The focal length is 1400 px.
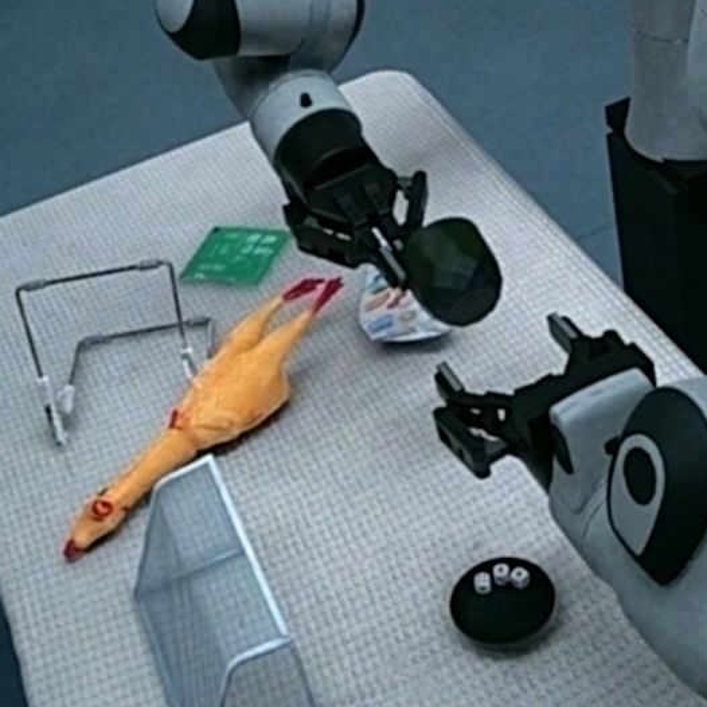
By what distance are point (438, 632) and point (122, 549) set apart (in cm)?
30.0

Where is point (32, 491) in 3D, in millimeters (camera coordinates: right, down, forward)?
(-294, 125, 1312)

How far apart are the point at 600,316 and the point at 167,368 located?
1.403 feet

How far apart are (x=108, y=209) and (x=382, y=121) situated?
1.107ft

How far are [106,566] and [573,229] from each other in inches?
60.50

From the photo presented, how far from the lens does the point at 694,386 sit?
76.7 cm

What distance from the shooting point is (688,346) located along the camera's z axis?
1.582m

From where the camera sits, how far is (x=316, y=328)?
1396 mm

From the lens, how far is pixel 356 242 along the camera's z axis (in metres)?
1.164

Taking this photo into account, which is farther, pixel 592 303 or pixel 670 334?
pixel 670 334

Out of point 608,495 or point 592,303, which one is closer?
point 608,495

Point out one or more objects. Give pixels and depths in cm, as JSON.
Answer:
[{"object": "white toy goal", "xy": [211, 635], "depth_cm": 100.4}, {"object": "silver wire stand", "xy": [65, 397], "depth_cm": 133.3}, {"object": "black dish", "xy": [488, 613], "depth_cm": 109.6}, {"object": "black cup", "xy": [452, 254], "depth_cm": 109.2}, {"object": "orange rubber chicken", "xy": [219, 409], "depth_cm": 126.3}, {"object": "green packet", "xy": [243, 266], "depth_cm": 148.5}]

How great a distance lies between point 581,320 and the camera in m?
1.325

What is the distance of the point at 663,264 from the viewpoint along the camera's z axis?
1.539 metres

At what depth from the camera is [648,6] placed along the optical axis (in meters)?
1.346

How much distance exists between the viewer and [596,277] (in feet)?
4.478

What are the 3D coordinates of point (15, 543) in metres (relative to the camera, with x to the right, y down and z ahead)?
(-0.298, 0.167, 1.268)
